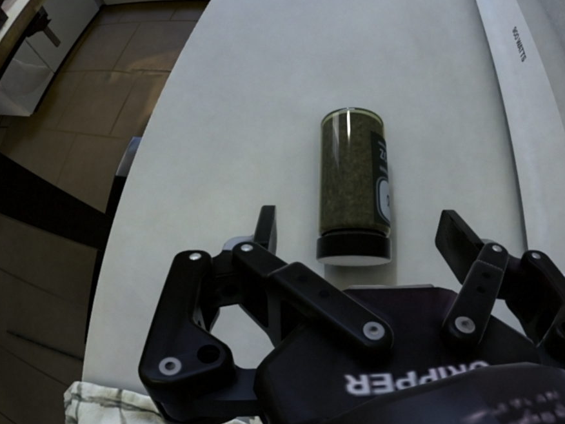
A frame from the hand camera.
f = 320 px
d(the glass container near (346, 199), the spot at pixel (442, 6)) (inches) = 11.3
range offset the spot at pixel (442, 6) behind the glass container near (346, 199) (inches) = 4.2
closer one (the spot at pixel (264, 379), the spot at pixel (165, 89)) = spot at pixel (264, 379)
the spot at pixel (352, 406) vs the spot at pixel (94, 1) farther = spot at pixel (94, 1)
